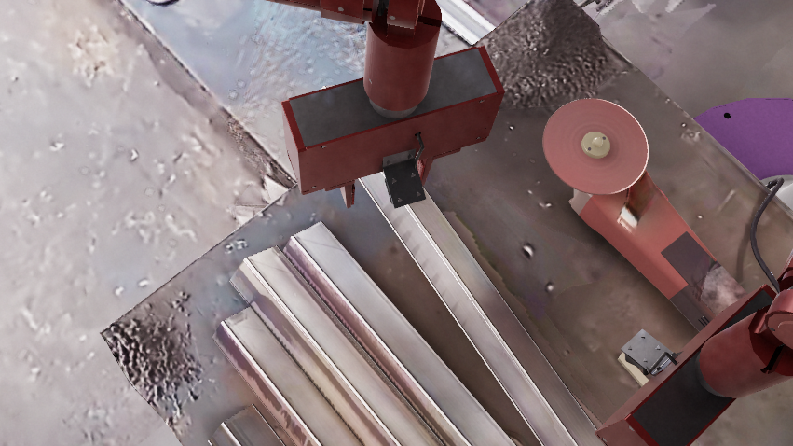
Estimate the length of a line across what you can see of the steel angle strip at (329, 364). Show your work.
Real size ≈ 6.0 cm
Endpoints: (310, 381), (357, 341)
Size in pixels = √((357 − 310)² + (381 − 341)²) = 62 px
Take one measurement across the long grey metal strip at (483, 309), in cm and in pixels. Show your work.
Real size ≈ 5.5 cm
Endpoints: (460, 327), (503, 296)
Size in pixels = √((503 − 460)² + (327 − 296)²) = 53 px
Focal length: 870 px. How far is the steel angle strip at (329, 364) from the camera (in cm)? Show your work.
Depth = focal length × real size ÷ size in pixels = 870 × 6.0 ÷ 62 = 84.2 cm
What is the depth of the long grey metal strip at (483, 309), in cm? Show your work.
Depth = focal length × real size ÷ size in pixels = 870 × 5.5 ÷ 53 = 90.3 cm
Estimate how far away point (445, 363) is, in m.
0.867
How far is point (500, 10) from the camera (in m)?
1.943
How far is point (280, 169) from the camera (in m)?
1.774
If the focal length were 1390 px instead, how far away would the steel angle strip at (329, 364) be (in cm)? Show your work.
Depth = focal length × real size ÷ size in pixels = 1390 × 6.0 ÷ 62 = 134.5 cm
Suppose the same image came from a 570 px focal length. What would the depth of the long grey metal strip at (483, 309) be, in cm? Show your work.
Depth = focal length × real size ÷ size in pixels = 570 × 5.5 ÷ 53 = 59.2 cm
